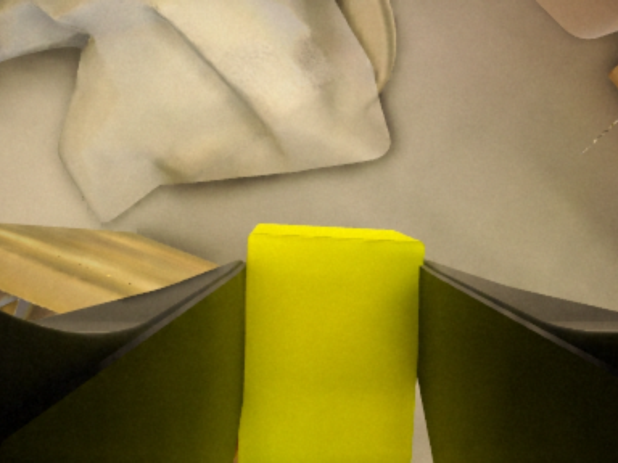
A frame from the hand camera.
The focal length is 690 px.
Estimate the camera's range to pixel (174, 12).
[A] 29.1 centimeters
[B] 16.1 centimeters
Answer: A
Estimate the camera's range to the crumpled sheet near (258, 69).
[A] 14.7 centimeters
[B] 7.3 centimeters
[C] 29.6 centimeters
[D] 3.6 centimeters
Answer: C
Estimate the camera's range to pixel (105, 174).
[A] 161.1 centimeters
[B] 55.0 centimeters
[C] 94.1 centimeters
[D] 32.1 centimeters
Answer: D
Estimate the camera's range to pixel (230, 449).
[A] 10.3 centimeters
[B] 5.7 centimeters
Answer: A
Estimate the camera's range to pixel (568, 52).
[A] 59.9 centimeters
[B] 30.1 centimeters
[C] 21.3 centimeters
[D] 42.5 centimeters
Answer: B
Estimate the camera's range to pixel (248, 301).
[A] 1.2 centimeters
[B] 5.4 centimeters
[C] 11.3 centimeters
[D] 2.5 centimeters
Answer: C
